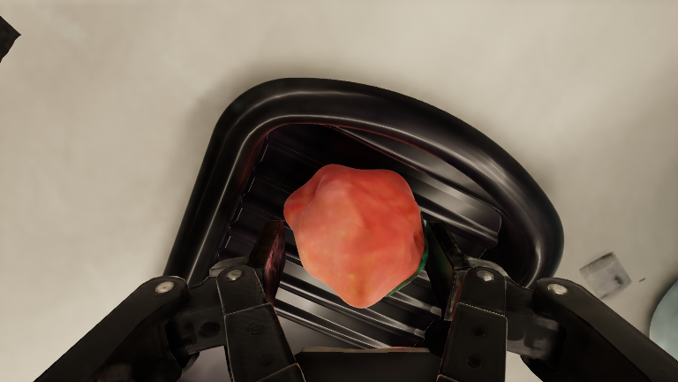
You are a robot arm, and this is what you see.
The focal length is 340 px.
Q1. Which one is less deep in the scene, the spot at <493, 324> or the spot at <272, 133>?
A1. Should be the spot at <493, 324>.

Q2. Let me check the distance from the spot at <272, 133> to the spot at <121, 47>.
A2. Roughly 2.8 in.

Q3. Measure the spot at <662, 380> to the spot at <469, 9>, straight line.
A3. The distance is about 5.1 in.

Q4. Please tell me whether the spot at <469, 9> or the spot at <662, 380> is farther from the camera.
A4. the spot at <469, 9>

Q5. From where this photo was taken, how far away is the spot at <82, 255>?
A5. I'd say 7.0 in.

Q6. closer to camera: the spot at <164, 292> or the spot at <121, 47>?
A6. The spot at <164, 292> is in front.

Q7. How far apart are the spot at <82, 255> and the spot at <164, 292> in real space, point to point?
A7. Close to 4.8 in.

